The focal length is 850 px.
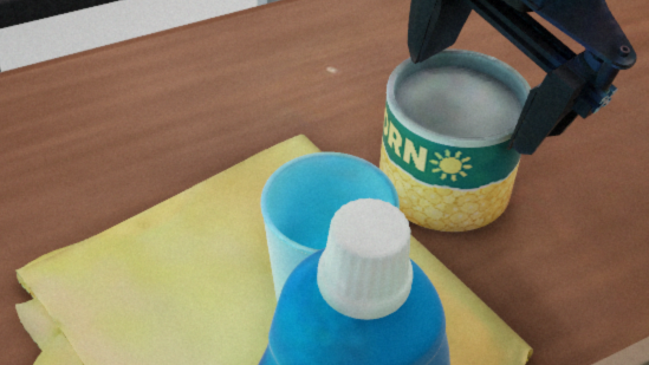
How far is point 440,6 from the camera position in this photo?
34.6 cm

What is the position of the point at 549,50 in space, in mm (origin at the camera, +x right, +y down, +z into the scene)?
(86, -50, 323)

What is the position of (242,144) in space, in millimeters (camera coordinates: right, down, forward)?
(-41, -19, 432)

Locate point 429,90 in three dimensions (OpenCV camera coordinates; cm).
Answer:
(4.8, -4.2, 39.0)

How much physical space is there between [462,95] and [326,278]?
0.186 m

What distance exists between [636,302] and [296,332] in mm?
199

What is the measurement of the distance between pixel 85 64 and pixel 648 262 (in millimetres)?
309

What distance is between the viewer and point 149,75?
46.9cm

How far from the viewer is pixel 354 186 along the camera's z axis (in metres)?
0.333

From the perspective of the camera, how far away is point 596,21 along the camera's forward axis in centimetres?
31.0

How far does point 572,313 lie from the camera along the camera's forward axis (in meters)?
0.364

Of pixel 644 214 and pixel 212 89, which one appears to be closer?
pixel 644 214

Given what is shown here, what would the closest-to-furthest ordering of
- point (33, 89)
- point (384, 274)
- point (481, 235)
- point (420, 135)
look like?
point (384, 274)
point (420, 135)
point (481, 235)
point (33, 89)

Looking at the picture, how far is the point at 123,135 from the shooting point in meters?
0.434

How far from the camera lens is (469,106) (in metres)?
0.382

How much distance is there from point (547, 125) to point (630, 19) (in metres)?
0.235

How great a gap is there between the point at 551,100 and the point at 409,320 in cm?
12.9

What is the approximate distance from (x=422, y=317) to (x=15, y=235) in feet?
0.730

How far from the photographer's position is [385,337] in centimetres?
22.8

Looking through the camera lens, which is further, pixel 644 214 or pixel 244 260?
pixel 644 214

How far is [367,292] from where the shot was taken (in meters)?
0.219

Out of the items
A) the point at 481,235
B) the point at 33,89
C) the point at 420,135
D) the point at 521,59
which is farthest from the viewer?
the point at 521,59

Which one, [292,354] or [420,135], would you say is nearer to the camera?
[292,354]
